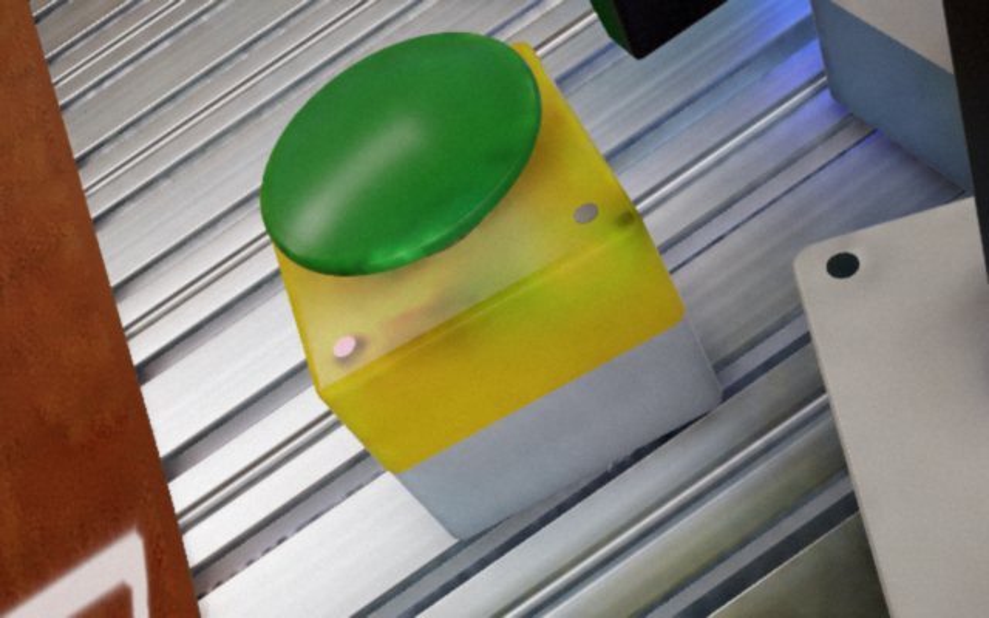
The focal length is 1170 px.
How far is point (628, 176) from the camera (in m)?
0.321
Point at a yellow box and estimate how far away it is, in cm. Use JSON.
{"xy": [473, 244], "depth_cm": 23.2}
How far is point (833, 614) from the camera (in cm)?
23.0
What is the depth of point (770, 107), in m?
0.316
